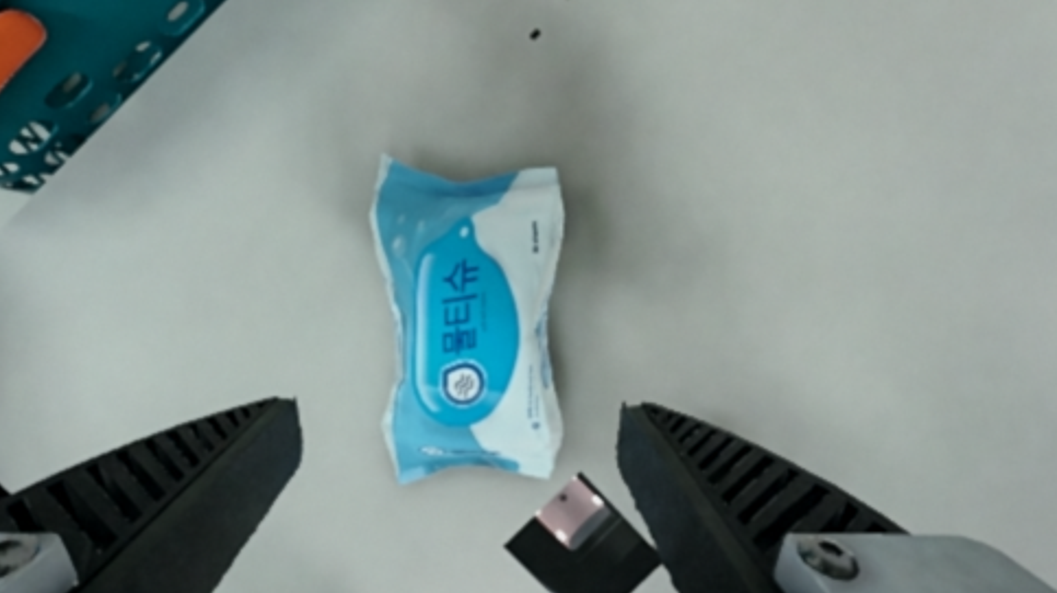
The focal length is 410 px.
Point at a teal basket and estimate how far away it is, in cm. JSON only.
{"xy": [57, 14], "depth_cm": 17.6}
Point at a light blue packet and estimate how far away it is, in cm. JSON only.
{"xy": [475, 397], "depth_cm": 16.7}
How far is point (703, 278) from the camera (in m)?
0.23
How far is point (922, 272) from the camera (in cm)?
22.8
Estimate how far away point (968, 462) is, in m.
0.23
